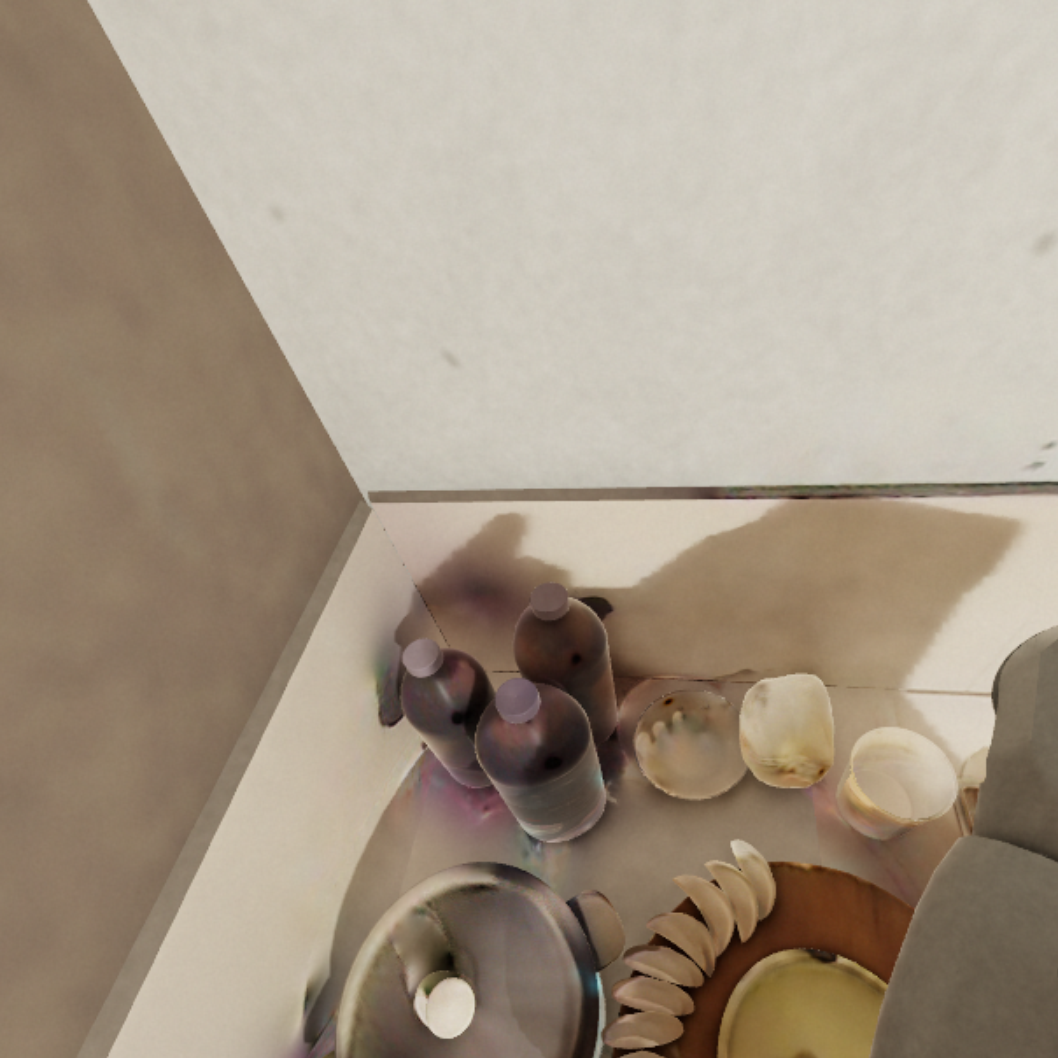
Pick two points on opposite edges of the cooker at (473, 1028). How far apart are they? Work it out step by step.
Physical span ≈ 24.0 cm
Opposite edges: (336, 1028), (598, 1028)
Apparent span = 598 - 336 = 262 px
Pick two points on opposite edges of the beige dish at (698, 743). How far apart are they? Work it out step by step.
Physical span ≈ 16.9 cm
Opposite edges: (681, 690), (696, 800)
Apparent span = √((696 - 681)² + (800 - 690)²) = 111 px
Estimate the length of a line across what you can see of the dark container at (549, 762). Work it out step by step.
Physical span ≈ 12.3 cm
Opposite edges: (494, 783), (595, 745)
Apparent span = √((595 - 494)² + (783 - 745)²) = 108 px
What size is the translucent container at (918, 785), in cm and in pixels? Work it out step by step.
Physical span ≈ 15.1 cm
Opposite edges: (872, 837), (923, 735)
Apparent span = √((923 - 872)² + (837 - 735)²) = 114 px
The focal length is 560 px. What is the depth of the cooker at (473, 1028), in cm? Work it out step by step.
Distance = focal length × physical span / apparent span = 560 × 24.0 / 262 = 51.3 cm
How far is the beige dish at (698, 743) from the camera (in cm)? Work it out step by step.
Distance = focal length × physical span / apparent span = 560 × 16.9 / 111 = 85.3 cm
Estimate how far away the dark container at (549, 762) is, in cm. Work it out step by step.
Distance = focal length × physical span / apparent span = 560 × 12.3 / 108 = 63.8 cm
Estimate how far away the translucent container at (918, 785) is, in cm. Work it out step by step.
Distance = focal length × physical span / apparent span = 560 × 15.1 / 114 = 74.2 cm
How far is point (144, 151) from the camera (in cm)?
40.1
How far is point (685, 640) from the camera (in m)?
0.845
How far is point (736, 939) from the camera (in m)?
0.592
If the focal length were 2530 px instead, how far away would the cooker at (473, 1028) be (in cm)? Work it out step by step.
Distance = focal length × physical span / apparent span = 2530 × 24.0 / 262 = 231.8 cm
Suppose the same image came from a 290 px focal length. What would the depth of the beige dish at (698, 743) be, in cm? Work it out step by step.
Distance = focal length × physical span / apparent span = 290 × 16.9 / 111 = 44.2 cm
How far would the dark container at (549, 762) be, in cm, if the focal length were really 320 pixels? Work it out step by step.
Distance = focal length × physical span / apparent span = 320 × 12.3 / 108 = 36.4 cm
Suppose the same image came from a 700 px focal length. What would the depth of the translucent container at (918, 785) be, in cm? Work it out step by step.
Distance = focal length × physical span / apparent span = 700 × 15.1 / 114 = 92.7 cm
